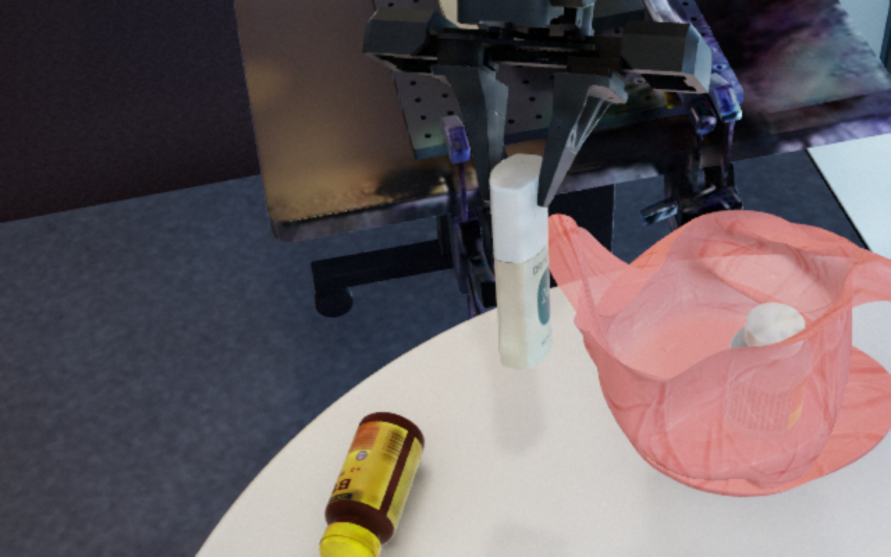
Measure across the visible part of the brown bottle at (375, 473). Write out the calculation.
True size ≈ 4.9 cm
Edge pixels: (344, 462), (410, 487)
Size in pixels = √((410 - 344)² + (487 - 462)²) = 71 px
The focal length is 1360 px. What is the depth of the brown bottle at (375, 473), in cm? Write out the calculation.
Depth = focal length · true size / size in pixels = 1360 · 4.9 / 71 = 93.9 cm
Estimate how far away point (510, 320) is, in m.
0.775
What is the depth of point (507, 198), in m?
0.734
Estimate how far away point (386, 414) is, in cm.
94.8
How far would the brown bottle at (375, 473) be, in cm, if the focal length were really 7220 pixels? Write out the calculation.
Depth = focal length · true size / size in pixels = 7220 · 4.9 / 71 = 498.3 cm
